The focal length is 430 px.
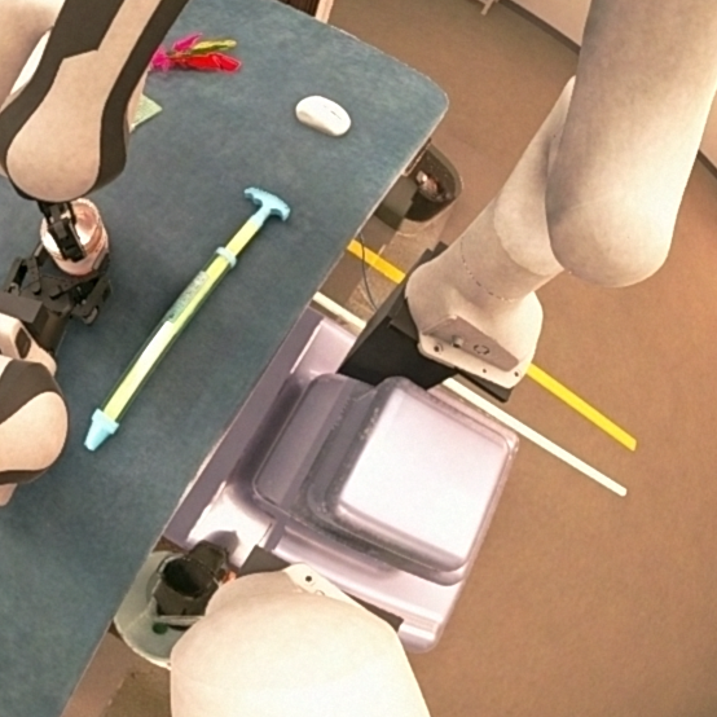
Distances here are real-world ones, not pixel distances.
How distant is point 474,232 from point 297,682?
0.442 metres

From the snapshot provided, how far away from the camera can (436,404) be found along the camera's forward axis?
547 mm

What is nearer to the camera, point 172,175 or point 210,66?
point 172,175

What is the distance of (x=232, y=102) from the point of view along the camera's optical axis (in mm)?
631

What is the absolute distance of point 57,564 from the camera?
38.9cm

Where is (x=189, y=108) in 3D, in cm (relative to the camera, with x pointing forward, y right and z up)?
(60.6, -29.2, 41.1)

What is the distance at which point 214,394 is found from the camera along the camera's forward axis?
503mm

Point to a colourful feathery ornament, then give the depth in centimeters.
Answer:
(205, 60), 62.7 centimeters

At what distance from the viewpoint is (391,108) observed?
0.726m

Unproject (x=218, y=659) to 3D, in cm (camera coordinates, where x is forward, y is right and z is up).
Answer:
(12.0, -4.9, -10.5)

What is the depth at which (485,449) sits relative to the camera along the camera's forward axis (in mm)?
545

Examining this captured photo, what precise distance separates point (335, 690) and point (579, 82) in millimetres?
366

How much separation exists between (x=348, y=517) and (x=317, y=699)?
377 mm

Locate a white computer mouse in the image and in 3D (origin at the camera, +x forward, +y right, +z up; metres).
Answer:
[330, 121], at (0.641, -0.050, 0.390)

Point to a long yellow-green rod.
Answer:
[221, 265]

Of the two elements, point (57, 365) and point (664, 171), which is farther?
point (57, 365)

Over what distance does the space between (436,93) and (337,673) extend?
94.6 centimetres

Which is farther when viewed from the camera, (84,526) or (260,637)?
(84,526)

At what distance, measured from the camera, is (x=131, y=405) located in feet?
1.541

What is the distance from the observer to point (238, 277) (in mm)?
552
